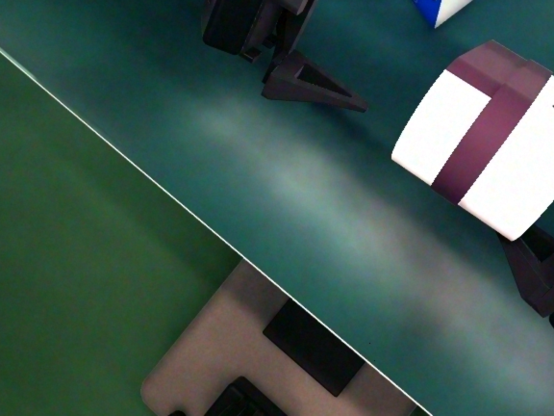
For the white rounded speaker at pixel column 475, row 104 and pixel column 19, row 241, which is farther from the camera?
pixel column 19, row 241
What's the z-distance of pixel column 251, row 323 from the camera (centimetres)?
109.6
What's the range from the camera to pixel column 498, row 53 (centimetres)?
36.1
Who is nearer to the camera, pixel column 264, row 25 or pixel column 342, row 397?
pixel column 264, row 25
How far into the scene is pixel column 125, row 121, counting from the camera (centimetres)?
58.3
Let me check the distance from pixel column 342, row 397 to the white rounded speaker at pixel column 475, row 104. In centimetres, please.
87.1
